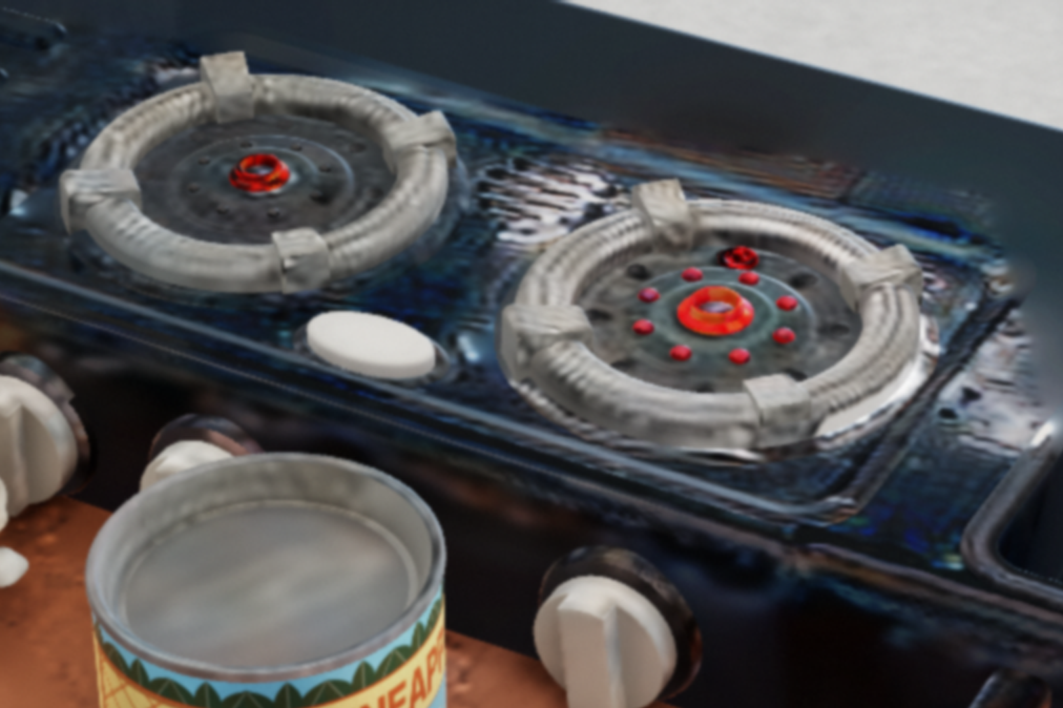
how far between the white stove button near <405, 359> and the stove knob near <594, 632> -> 7.8cm.
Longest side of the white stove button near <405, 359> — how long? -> 2.8cm.
